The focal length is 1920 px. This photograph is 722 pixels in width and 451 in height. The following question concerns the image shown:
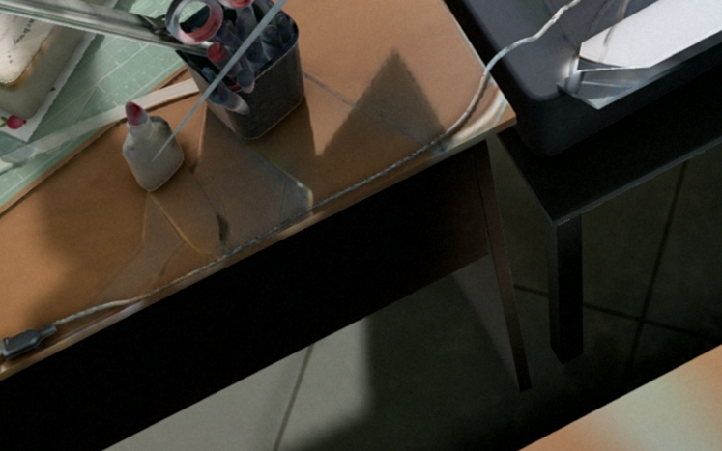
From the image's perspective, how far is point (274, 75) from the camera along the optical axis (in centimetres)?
156.1

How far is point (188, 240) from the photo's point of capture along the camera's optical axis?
159.1 centimetres

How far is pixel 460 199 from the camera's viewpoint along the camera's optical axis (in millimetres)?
1744

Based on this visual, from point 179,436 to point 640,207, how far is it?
624mm

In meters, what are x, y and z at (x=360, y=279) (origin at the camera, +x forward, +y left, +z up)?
(1.787, 0.001, -0.050)

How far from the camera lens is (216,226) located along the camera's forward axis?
5.228ft

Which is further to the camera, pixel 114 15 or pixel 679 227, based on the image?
pixel 679 227

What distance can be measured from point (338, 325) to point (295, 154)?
0.289 m

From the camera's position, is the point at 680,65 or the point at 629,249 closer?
the point at 680,65

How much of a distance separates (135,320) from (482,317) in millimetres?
690

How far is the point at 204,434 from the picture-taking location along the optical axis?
2285 mm

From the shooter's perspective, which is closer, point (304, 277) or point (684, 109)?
point (304, 277)

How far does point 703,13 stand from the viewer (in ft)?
5.633

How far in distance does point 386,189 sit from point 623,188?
332 mm

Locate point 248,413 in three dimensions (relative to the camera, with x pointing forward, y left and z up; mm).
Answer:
(2289, 133, -224)

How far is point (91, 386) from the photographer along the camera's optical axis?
1709 mm

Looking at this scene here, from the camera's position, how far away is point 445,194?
5.644 ft
